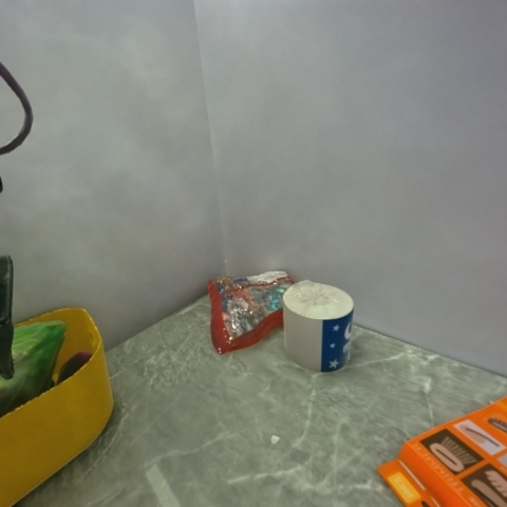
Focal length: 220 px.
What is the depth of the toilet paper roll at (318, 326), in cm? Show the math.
Actual span ≈ 14.1 cm
Edge pixels: (318, 283), (318, 371)
Span in pixels = 371 - 283 = 88 px
Depth = focal length · actual span / span in pixels = 220 · 14.1 / 88 = 35.2 cm
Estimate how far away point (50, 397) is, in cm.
23.2
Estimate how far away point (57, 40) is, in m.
0.350
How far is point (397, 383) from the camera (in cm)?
31.6
